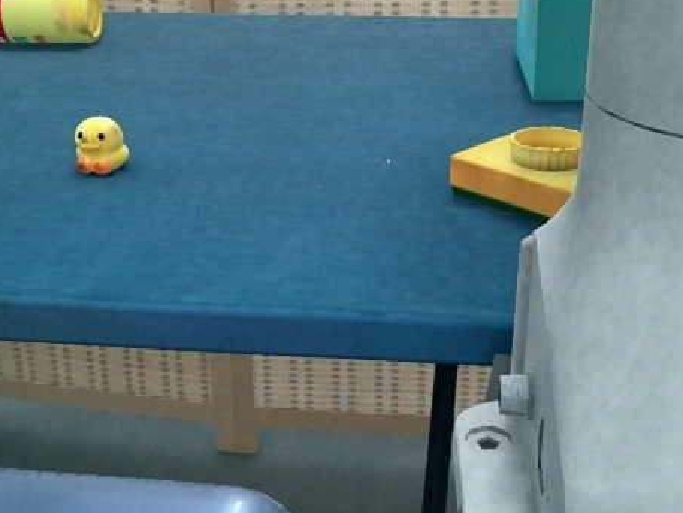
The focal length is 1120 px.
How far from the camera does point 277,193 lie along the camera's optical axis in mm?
707

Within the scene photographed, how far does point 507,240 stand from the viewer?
63.3cm

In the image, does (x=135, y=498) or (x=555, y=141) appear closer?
(x=135, y=498)

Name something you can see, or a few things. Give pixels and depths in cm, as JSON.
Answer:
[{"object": "yellow rubber duck", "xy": [91, 136], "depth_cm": 73.2}, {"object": "round yellow container", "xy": [537, 153], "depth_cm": 65.6}]

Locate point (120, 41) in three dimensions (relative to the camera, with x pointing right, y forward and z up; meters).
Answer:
(-0.217, 1.103, 0.211)

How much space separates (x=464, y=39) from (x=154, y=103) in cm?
34.3

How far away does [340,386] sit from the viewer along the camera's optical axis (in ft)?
5.608

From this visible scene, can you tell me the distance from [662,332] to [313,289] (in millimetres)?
288

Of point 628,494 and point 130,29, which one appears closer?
point 628,494

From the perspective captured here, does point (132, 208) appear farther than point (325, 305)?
Yes

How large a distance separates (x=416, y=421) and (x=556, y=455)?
4.628ft

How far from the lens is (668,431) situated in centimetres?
29.4

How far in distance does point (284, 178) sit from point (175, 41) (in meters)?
0.421

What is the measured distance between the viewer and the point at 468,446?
0.408 metres

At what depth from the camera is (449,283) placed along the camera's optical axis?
0.582 metres

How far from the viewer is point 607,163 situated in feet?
1.113

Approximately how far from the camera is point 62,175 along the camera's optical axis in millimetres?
743

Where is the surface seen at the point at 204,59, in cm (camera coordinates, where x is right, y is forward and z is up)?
(-12.6, 103.2, 18.1)
